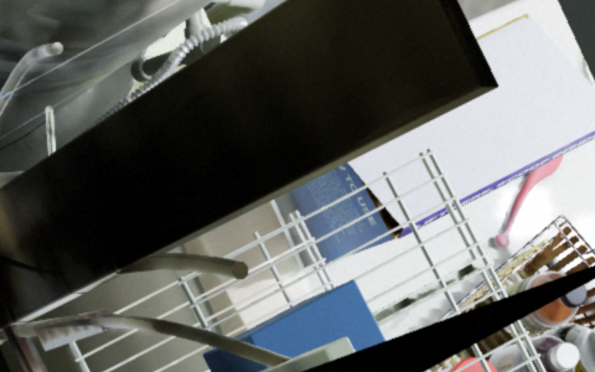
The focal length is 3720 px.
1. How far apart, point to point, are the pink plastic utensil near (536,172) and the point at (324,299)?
Roughly 1.03 metres.
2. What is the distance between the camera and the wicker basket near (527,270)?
Roughly 4.45 metres.
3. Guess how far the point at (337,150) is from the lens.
Roughly 2.98 metres.
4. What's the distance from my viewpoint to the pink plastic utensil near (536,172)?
Roughly 4.47 metres.
